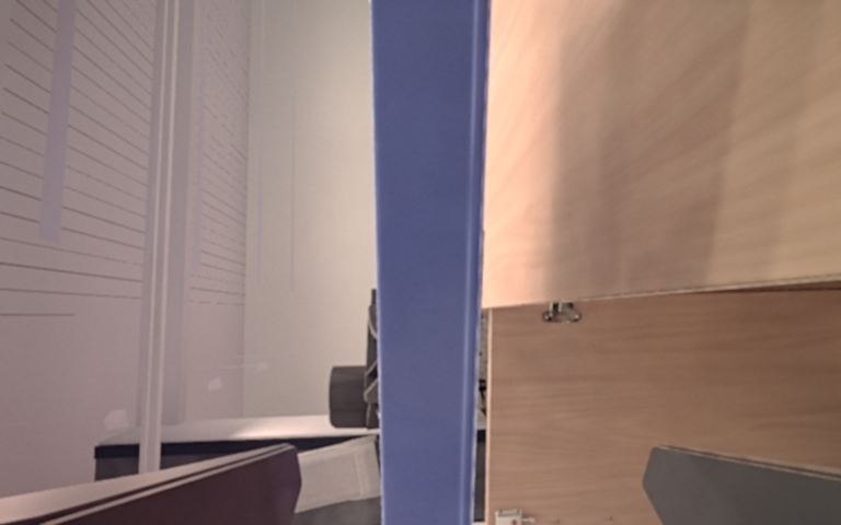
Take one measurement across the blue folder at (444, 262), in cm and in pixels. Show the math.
Real span ≈ 3.7 cm
Edge pixels: (375, 262), (483, 262)
Span in pixels = 483 - 375 = 108 px
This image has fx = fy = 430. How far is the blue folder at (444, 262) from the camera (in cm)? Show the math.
Distance from the camera = focal length · real span / span in pixels = 430 · 3.7 / 108 = 14.7 cm
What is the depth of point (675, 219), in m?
0.19
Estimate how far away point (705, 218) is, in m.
0.17
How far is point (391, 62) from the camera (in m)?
0.13
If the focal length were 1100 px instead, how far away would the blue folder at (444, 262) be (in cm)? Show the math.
Distance from the camera = focal length · real span / span in pixels = 1100 · 3.7 / 108 = 37.7 cm
